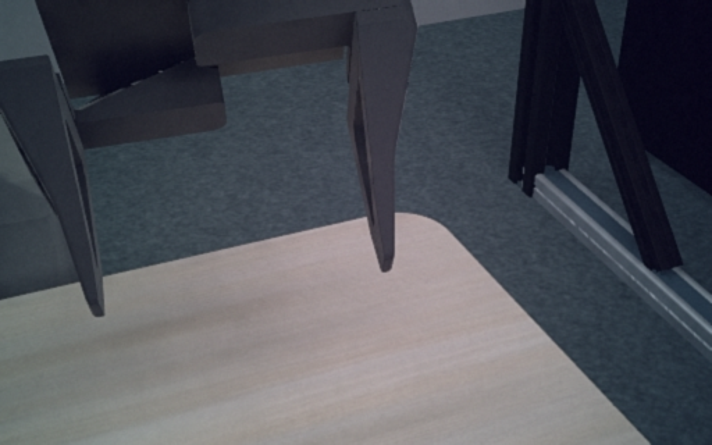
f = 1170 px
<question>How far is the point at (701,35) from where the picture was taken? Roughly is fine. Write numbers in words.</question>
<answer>one hundred seventy-four centimetres</answer>
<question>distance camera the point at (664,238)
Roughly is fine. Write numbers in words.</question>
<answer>one hundred sixty-one centimetres</answer>
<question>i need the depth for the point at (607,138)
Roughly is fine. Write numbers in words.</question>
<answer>one hundred sixty-four centimetres</answer>
